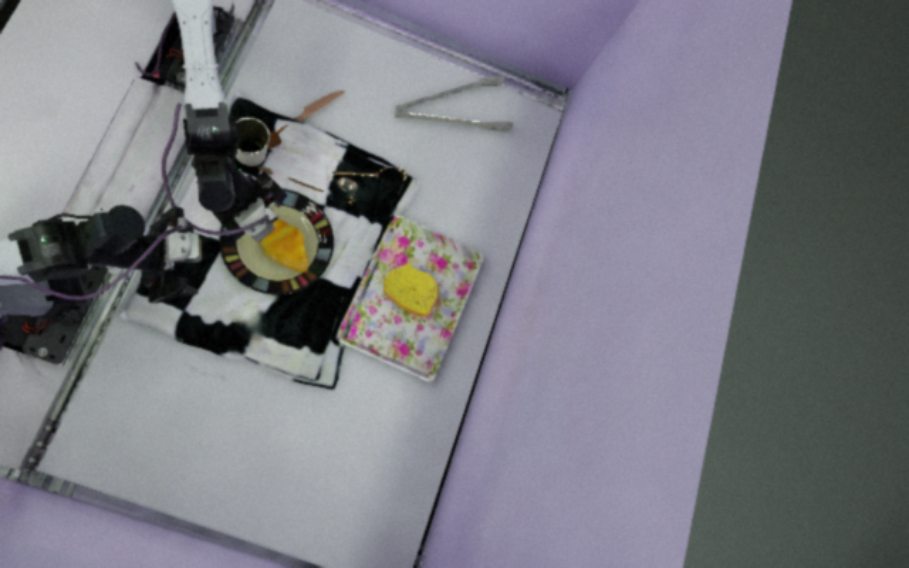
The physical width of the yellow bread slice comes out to 0.11 m.
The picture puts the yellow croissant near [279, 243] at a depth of 1.51 m.
